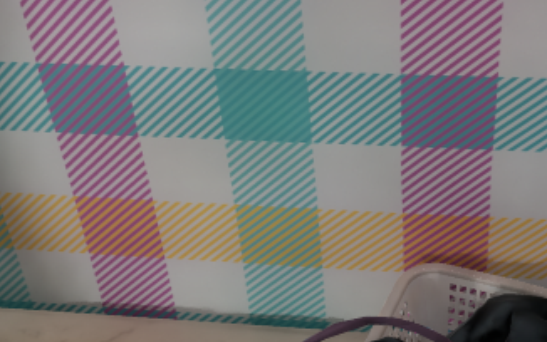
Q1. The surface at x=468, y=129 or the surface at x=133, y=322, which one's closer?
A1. the surface at x=468, y=129

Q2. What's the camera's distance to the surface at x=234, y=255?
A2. 1224mm

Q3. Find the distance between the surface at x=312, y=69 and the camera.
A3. 1040mm

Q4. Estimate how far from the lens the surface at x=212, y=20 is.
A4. 1022mm

